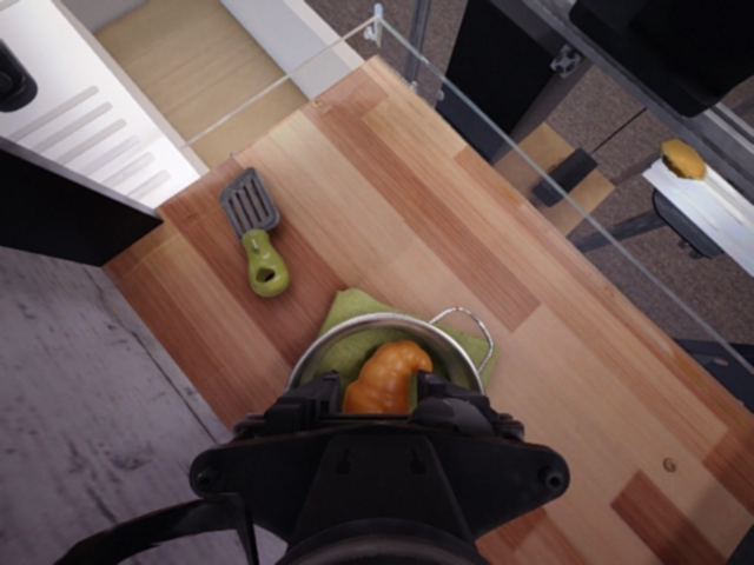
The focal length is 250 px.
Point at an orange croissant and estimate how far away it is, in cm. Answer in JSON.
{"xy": [375, 384], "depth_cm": 12.4}
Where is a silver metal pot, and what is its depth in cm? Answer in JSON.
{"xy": [311, 361], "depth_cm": 12.4}
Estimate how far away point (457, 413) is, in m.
0.078
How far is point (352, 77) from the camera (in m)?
0.190
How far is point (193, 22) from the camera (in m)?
0.305
